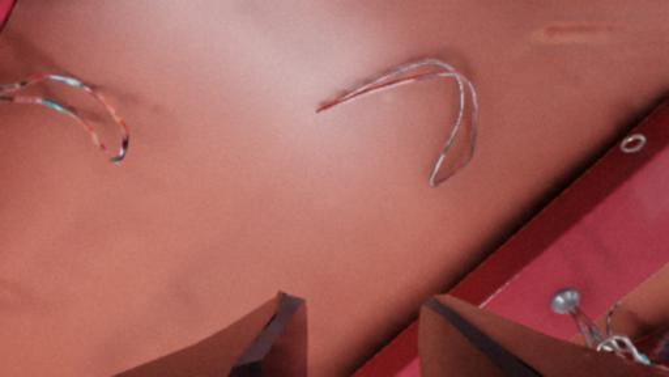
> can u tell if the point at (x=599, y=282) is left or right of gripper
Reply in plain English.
Pretty sure it's right.
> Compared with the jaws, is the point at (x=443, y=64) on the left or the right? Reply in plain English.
Right.
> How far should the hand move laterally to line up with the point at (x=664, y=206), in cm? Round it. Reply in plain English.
10 centimeters right, roughly.
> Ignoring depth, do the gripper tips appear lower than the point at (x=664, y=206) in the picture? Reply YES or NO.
YES.
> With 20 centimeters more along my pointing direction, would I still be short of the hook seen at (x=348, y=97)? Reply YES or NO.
NO
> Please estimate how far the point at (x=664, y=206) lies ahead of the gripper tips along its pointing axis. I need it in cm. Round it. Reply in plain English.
About 7 centimeters.
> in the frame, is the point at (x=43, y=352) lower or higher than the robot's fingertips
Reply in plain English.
The point at (x=43, y=352) is lower in the frame.
